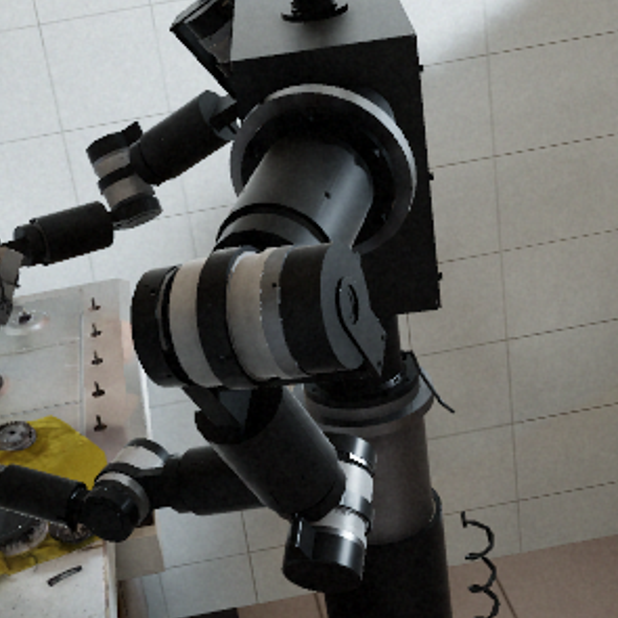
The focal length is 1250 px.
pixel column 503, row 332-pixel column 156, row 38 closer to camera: Pixel column 156, row 38.
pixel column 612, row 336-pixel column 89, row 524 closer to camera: Pixel column 89, row 524.
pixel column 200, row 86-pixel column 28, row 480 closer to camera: Pixel column 28, row 480.
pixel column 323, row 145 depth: 1.05 m.
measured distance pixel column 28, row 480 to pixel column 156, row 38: 1.16 m.
